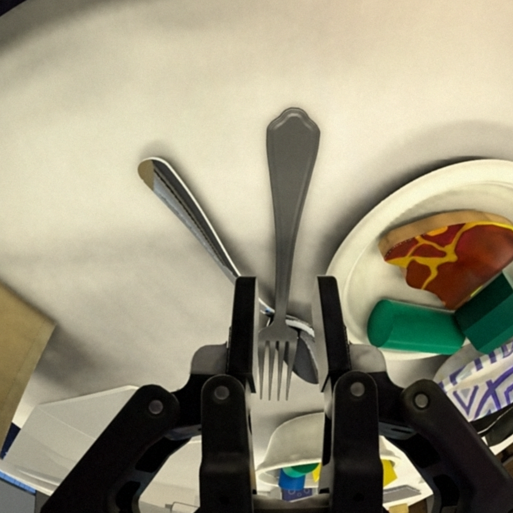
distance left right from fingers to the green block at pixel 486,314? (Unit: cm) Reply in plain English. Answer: 11.8 centimeters right.
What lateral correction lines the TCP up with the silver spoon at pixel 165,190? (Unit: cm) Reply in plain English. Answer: Should be 5.3 centimeters left.
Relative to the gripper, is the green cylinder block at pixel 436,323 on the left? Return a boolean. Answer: False
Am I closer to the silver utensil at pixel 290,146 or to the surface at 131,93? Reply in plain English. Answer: Should be the silver utensil at pixel 290,146.
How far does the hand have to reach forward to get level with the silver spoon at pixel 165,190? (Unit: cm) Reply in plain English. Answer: Looks like 4.3 centimeters.
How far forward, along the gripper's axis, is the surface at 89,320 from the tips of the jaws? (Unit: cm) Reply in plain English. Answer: 3.3 centimeters.
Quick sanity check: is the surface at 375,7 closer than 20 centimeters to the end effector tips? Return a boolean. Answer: True
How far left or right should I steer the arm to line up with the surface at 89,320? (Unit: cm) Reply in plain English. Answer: Something like 14.0 centimeters left.
